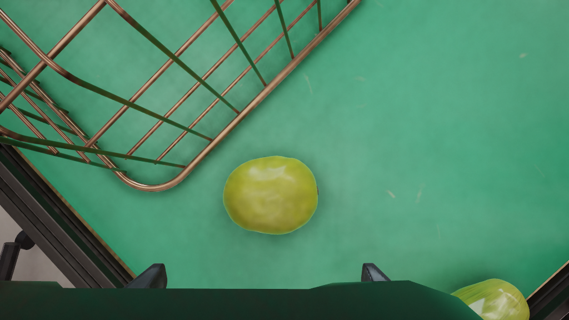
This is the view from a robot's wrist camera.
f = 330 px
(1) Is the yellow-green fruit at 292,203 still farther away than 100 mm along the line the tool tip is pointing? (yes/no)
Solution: no
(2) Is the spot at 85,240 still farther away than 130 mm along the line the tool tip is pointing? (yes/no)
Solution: no
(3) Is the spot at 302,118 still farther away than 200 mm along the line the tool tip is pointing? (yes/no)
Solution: no
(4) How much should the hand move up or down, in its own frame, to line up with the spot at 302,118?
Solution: up by 33 mm
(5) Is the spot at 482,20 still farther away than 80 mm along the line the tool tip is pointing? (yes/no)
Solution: yes
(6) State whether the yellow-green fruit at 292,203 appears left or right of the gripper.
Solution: right
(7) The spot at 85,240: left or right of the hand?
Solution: left
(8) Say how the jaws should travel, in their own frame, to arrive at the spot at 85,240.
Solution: left by 125 mm, down by 44 mm, forward by 80 mm
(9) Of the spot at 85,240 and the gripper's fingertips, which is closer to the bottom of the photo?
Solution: the gripper's fingertips
